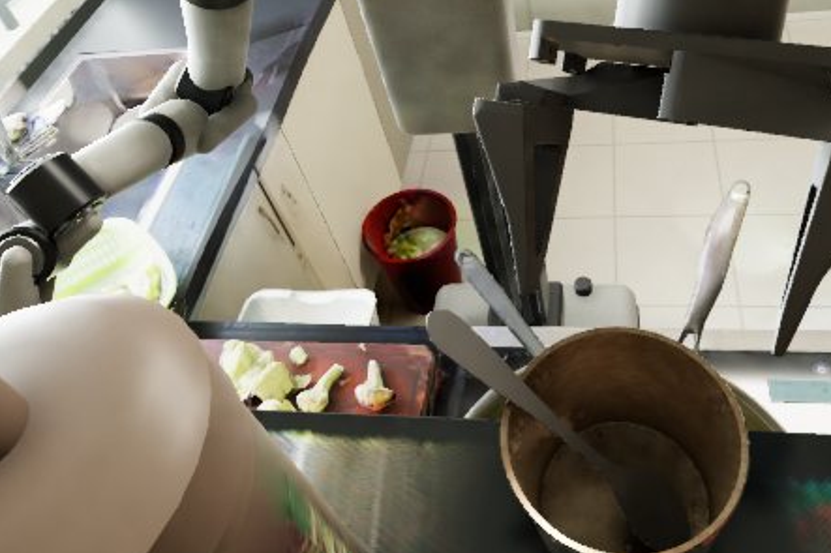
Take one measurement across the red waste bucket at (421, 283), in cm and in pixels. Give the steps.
Physical size ≈ 21.8 cm
Opposite edges: (383, 271), (455, 222)
Apparent size = √((455 - 383)² + (271 - 222)²) = 87 px
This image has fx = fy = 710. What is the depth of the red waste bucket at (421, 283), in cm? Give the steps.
Depth = focal length · physical size / apparent size = 710 · 21.8 / 87 = 177.9 cm
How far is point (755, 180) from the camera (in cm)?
202.7
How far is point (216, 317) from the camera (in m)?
1.140
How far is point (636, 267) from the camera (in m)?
1.889
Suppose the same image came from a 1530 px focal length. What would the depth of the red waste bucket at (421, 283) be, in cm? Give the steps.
Depth = focal length · physical size / apparent size = 1530 · 21.8 / 87 = 383.4 cm
